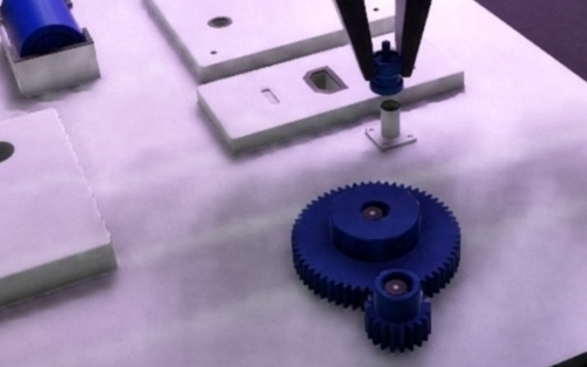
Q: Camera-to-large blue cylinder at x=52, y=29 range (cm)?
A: 46.8
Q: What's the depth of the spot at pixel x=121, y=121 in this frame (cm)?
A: 45.4
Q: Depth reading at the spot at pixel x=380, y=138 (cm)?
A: 42.5
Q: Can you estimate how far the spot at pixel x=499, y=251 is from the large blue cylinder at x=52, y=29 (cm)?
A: 23.9
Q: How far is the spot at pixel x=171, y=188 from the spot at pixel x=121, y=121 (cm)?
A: 6.1
